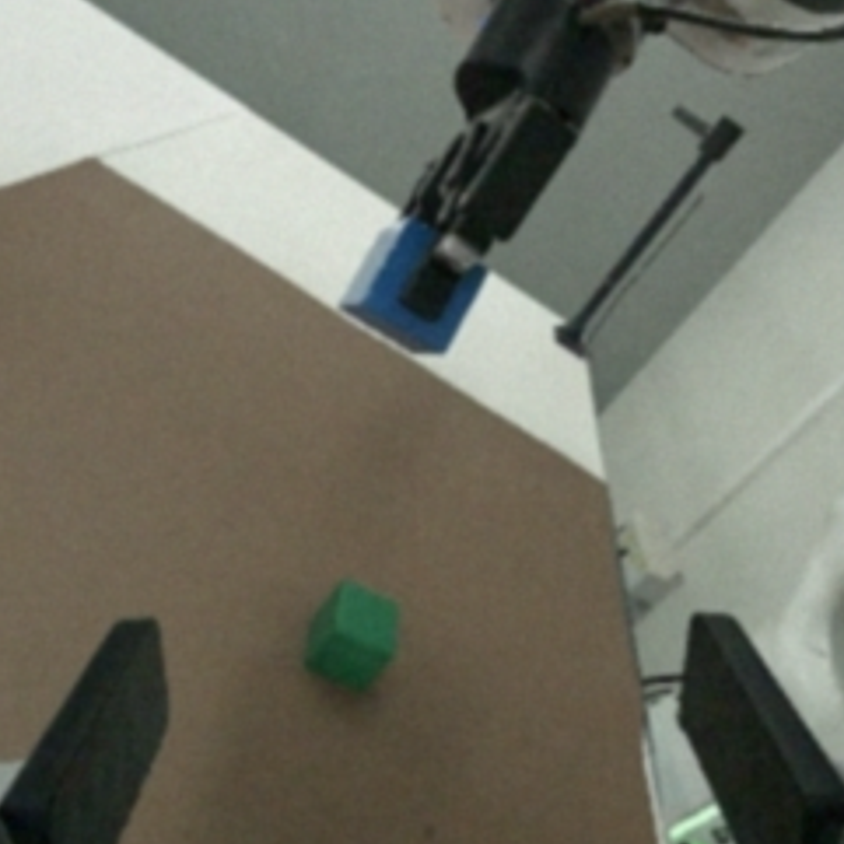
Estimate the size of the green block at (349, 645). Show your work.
Real span ≈ 6.8 cm
Edge pixels: (333, 682), (374, 592)
Span in the image = √((374 − 333)² + (682 − 592)²) = 99 px
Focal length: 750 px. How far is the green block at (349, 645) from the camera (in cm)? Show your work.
Depth = focal length × real span ÷ span in the image = 750 × 6.8 ÷ 99 = 51.5 cm
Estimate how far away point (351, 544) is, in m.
0.66
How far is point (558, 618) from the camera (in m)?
0.75
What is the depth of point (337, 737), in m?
0.50
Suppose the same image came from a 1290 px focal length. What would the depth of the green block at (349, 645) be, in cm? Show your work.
Depth = focal length × real span ÷ span in the image = 1290 × 6.8 ÷ 99 = 88.6 cm
